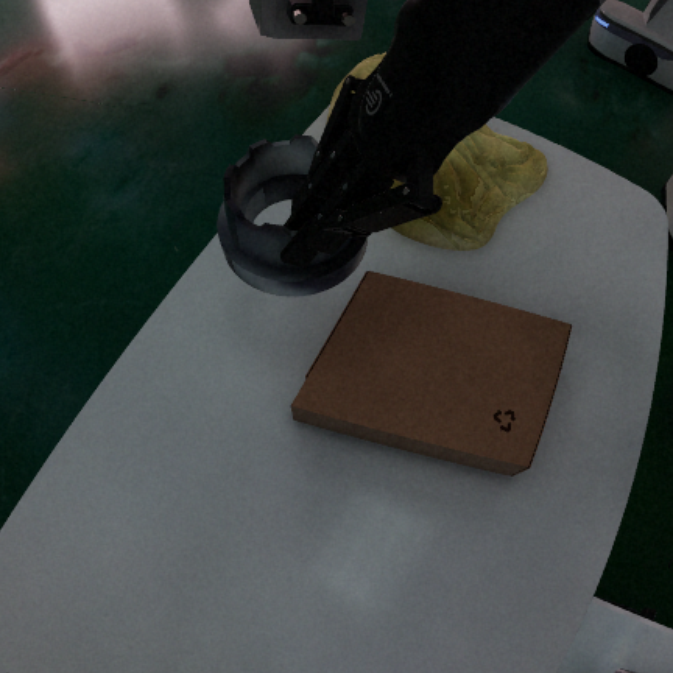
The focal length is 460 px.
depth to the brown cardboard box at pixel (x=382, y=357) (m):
0.45
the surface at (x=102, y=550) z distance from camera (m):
0.39
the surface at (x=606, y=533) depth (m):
0.42
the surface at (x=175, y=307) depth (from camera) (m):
0.52
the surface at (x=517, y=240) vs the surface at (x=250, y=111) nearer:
surface at (x=517, y=240)
